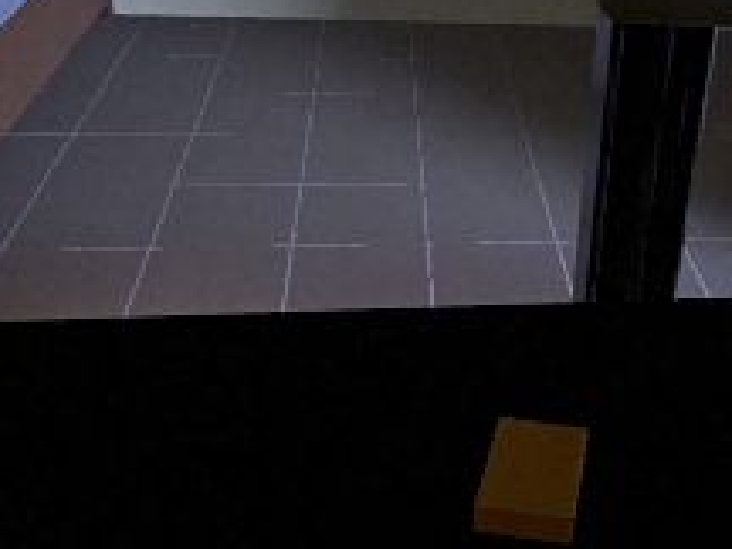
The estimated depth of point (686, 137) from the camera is 91 cm.
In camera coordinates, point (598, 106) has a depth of 95 cm.
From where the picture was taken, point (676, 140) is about 93 cm away.
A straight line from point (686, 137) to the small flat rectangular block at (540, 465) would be 65 cm long.
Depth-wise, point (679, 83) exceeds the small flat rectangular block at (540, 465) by 55 cm.
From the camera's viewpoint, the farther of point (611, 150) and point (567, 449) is point (611, 150).
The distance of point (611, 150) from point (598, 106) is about 6 cm.
